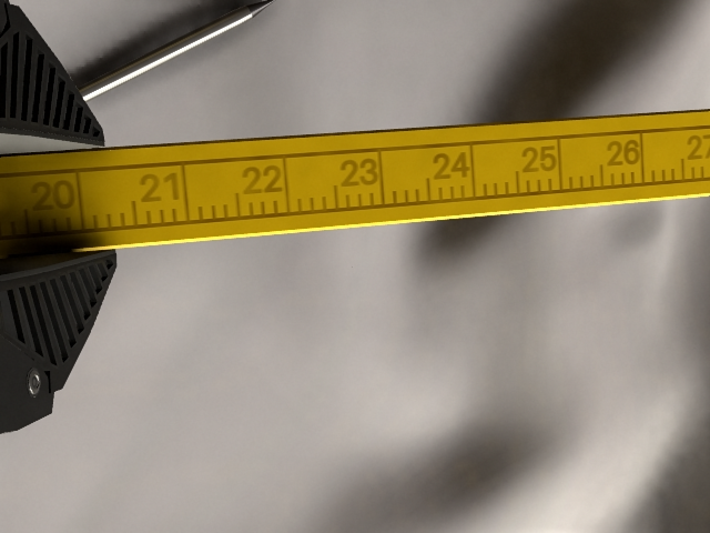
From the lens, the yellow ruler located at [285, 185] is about 214 millimetres away.
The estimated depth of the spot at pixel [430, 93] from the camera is 402 millimetres.
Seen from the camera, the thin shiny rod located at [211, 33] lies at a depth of 365 millimetres.
